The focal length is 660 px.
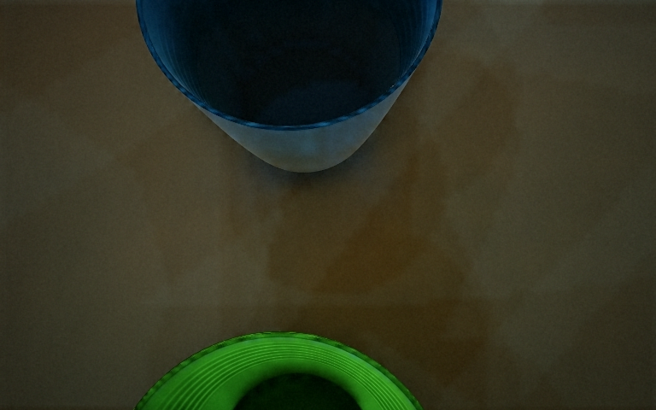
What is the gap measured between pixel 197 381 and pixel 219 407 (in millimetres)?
44

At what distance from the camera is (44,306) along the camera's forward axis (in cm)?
23.5

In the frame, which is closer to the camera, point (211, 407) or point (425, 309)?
point (211, 407)

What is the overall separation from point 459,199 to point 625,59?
0.09m

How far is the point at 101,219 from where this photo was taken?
24.1 cm

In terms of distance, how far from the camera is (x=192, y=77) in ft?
0.65

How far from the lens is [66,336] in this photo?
0.763 feet

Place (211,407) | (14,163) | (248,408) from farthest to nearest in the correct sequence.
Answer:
(14,163), (248,408), (211,407)

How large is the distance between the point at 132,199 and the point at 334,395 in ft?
0.33

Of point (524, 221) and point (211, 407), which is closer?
point (211, 407)

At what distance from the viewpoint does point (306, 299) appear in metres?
0.23

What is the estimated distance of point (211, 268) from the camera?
0.778 feet

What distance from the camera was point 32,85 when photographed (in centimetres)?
25.2

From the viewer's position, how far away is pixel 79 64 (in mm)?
254

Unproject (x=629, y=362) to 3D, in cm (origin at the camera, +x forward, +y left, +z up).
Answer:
(22.9, -10.5, -5.5)

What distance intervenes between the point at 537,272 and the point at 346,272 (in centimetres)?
6.8

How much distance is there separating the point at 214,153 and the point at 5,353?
4.00 inches

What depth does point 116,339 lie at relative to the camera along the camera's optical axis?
232 millimetres

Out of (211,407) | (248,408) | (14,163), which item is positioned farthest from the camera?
(14,163)

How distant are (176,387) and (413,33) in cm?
11.4

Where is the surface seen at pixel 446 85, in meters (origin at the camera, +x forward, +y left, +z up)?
(0.250, -0.045, 0.045)

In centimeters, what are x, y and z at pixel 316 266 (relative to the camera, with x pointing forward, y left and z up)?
(23.7, 0.4, -2.2)

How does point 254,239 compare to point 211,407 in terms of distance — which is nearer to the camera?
point 211,407
